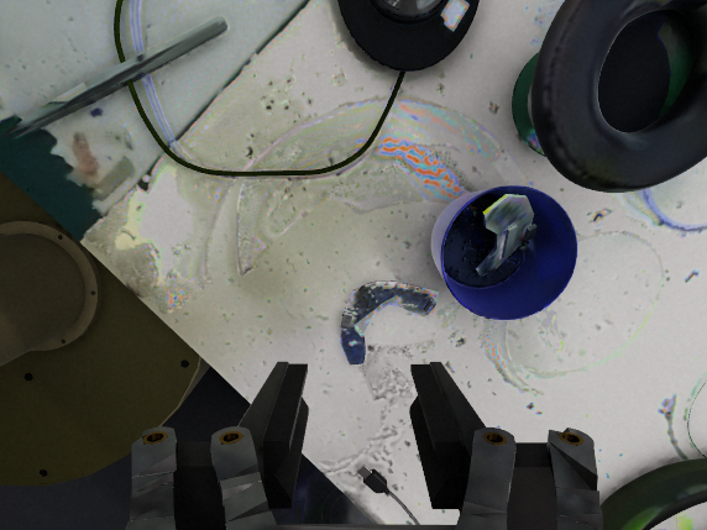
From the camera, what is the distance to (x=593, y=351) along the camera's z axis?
0.278m

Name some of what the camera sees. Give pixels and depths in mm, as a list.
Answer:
- blue curved band (373, 303): 269 mm
- grey metal tweezers (36, 121): 242 mm
- black usb plug (371, 482): 286 mm
- grey angular scrap (511, 234): 232 mm

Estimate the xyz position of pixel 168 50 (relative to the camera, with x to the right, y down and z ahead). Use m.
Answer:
(-0.098, -0.114, 0.242)

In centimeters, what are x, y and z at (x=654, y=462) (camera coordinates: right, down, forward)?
(19.2, 12.6, 29.2)

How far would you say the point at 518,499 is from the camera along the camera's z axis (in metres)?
0.116

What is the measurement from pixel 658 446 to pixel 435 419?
0.773 ft

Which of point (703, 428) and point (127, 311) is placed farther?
point (127, 311)

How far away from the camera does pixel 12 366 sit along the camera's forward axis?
68.6 centimetres

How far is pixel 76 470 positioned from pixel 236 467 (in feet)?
2.575

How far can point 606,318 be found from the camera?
0.900ft

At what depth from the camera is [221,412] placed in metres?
1.082

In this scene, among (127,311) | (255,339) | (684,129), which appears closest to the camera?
(684,129)

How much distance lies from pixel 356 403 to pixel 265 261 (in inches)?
4.11

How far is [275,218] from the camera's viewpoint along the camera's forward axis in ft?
0.861

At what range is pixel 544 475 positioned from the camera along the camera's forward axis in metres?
0.115

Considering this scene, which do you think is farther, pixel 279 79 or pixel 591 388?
pixel 591 388

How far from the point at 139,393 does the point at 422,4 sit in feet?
2.214

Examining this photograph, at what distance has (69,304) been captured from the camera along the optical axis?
0.619 m
